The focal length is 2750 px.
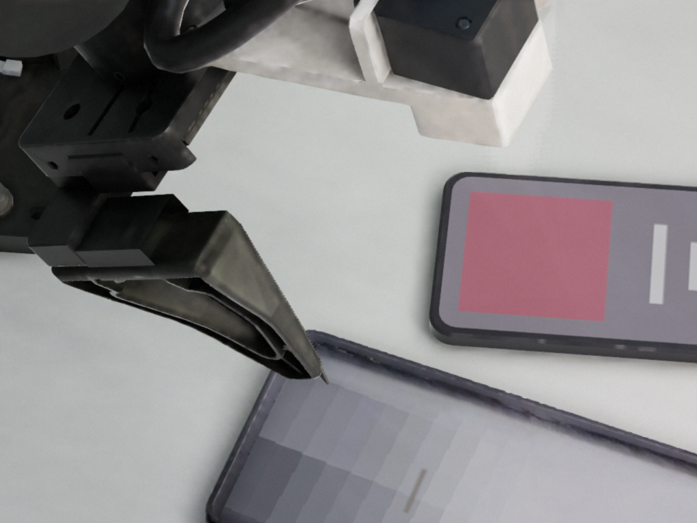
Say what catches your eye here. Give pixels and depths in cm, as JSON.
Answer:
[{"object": "grey phone", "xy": [503, 271], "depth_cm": 87.8}]

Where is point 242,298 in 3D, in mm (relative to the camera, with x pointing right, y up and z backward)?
(-28, -10, -733)

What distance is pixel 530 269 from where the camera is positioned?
87.8 centimetres

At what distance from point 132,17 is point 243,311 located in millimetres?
87

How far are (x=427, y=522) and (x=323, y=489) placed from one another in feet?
0.111

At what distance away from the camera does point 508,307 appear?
87.0 cm

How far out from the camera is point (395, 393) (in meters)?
0.863

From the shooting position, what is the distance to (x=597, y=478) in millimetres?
843

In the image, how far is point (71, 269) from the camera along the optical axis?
752mm

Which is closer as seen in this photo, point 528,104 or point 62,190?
point 528,104

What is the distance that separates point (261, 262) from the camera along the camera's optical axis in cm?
73.8

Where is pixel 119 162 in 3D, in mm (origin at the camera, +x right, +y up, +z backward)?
(-60, 26, -726)

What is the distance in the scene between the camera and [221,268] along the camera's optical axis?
72.1cm

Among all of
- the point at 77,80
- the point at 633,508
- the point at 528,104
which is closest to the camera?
the point at 528,104

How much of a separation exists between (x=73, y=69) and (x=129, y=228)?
57 millimetres

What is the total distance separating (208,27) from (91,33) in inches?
2.02

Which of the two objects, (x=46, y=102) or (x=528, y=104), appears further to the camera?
(x=46, y=102)

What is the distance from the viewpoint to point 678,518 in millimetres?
835
